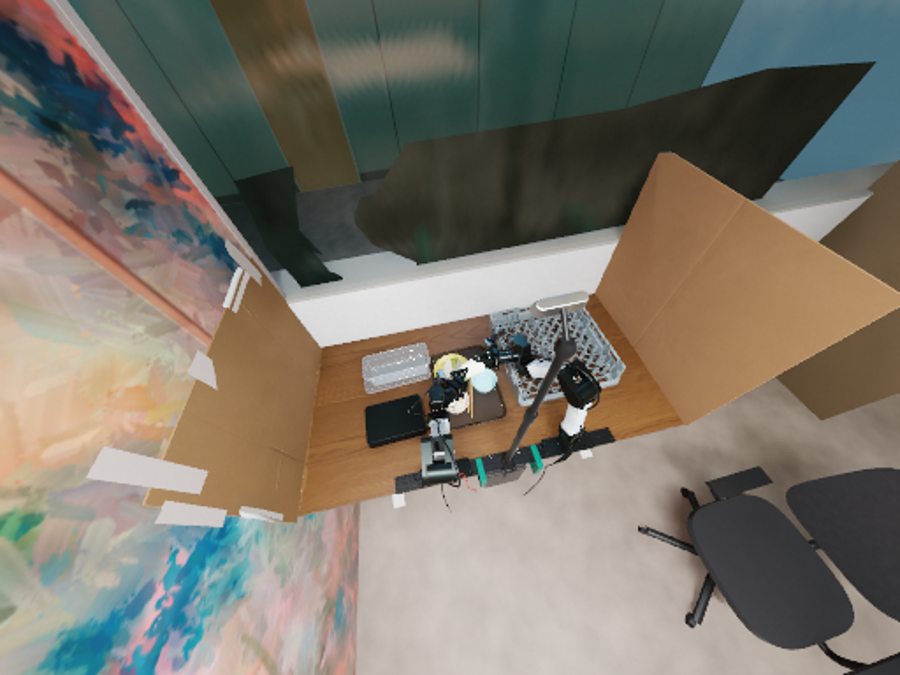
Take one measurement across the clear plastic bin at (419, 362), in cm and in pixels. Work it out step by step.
True size: about 33.5 cm
Opposite edges: (362, 372), (428, 357)
Size in the image = sqrt((428 - 362)^2 + (372 - 357)^2) = 68 px
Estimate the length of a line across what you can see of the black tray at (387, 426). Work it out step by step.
True size: about 18.0 cm
Opposite edges: (389, 401), (399, 440)
Size in the image = sqrt((399 - 389)^2 + (440 - 401)^2) = 40 px
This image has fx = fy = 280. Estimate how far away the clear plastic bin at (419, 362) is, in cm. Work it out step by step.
Distance = focal length * true size / size in the image = 280 * 33.5 / 68 = 137.9 cm
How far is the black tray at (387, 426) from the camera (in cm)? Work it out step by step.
Distance = focal length * true size / size in the image = 280 * 18.0 / 40 = 126.0 cm
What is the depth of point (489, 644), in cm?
136.2
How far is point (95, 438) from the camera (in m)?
0.51
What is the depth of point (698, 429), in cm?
188.6
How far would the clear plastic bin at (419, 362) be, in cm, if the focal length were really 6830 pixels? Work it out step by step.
Distance = focal length * true size / size in the image = 6830 * 33.5 / 68 = 3364.8 cm
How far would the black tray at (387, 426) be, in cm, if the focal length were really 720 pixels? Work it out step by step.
Distance = focal length * true size / size in the image = 720 * 18.0 / 40 = 324.0 cm
